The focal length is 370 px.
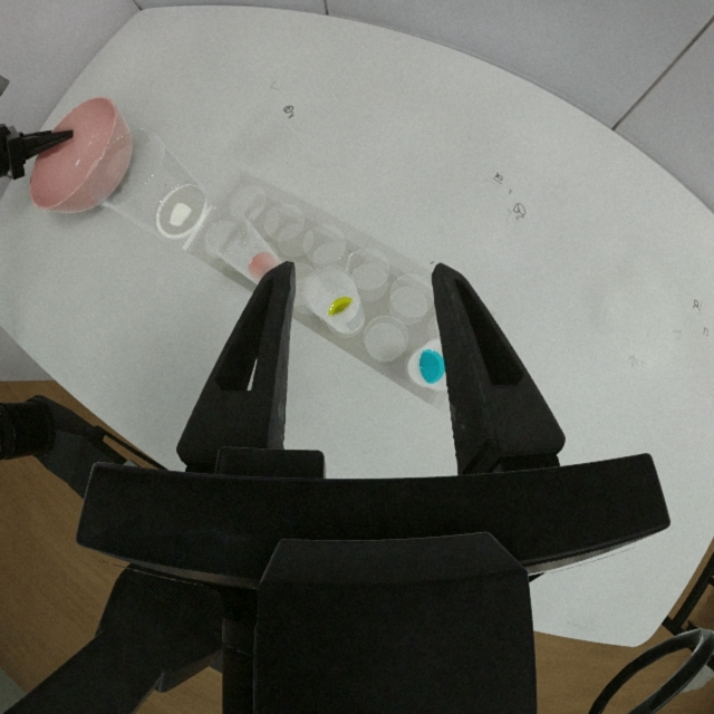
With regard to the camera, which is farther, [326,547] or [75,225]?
[75,225]

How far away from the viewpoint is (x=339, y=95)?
0.336 meters

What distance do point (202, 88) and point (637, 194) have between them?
1.786ft

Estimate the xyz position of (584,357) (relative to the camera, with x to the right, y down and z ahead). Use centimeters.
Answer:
(22.0, 0.1, 30.9)

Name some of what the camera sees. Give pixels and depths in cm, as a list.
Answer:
- test tube (324, 286): 23.4 cm
- clear beaker (162, 190): 25.5 cm

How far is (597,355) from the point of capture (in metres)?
0.308

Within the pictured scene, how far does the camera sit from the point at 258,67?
0.345 metres

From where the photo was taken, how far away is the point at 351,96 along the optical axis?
0.335m

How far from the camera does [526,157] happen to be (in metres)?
0.321

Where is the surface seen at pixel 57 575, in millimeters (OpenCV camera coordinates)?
(-1386, 1009, 1082)

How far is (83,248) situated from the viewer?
0.349 meters

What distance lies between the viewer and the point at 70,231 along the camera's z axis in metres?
0.352

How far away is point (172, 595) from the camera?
317 millimetres

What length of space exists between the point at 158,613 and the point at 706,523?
2.188 feet

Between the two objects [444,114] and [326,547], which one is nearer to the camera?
[326,547]

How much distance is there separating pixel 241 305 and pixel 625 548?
1.601ft

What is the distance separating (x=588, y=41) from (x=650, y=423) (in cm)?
41.0

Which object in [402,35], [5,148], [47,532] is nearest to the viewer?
[5,148]
